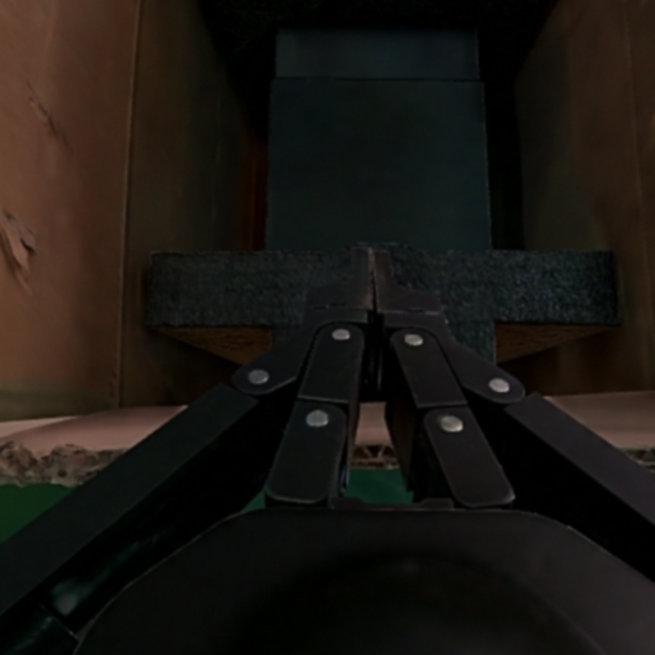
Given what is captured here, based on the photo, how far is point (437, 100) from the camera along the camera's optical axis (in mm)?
437

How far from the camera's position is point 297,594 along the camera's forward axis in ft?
0.23

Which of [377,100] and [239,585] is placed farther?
[377,100]

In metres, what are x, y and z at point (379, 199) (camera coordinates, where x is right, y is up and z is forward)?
(0.041, 0.100, 0.428)

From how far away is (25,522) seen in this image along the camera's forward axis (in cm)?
102.6

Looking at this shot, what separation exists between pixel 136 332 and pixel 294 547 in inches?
10.55

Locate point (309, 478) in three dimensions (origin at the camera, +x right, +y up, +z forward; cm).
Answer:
(-0.3, -2.3, 8.9)

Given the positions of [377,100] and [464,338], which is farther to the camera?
[377,100]

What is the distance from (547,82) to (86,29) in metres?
0.34

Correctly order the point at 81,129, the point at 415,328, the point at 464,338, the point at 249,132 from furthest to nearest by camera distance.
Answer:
the point at 249,132
the point at 464,338
the point at 81,129
the point at 415,328

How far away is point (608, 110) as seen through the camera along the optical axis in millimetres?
329

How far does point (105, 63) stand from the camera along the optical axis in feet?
0.93

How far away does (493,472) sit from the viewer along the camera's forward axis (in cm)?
9.1

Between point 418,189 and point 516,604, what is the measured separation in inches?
15.37

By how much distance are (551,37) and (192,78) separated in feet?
0.93

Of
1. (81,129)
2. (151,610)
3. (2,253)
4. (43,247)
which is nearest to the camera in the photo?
(151,610)

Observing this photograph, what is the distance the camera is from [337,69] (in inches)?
17.51

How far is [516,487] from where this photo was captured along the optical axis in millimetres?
109

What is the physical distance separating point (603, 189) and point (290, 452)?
1.046ft

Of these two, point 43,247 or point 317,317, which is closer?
point 317,317

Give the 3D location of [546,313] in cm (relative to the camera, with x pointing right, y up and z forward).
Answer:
(12.3, 0.8, 30.8)

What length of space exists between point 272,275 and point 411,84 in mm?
231

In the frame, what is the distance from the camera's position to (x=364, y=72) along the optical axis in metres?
0.44
